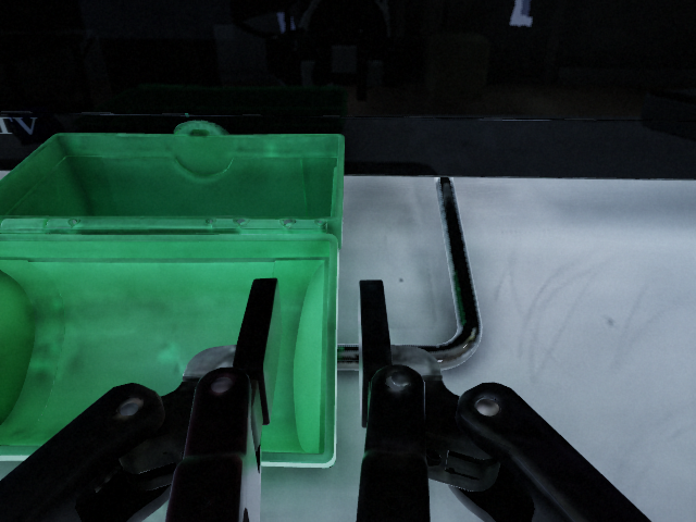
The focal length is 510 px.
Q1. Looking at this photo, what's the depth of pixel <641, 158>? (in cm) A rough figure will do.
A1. 25

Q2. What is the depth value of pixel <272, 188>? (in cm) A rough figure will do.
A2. 26

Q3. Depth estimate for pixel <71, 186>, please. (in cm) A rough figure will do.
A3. 25

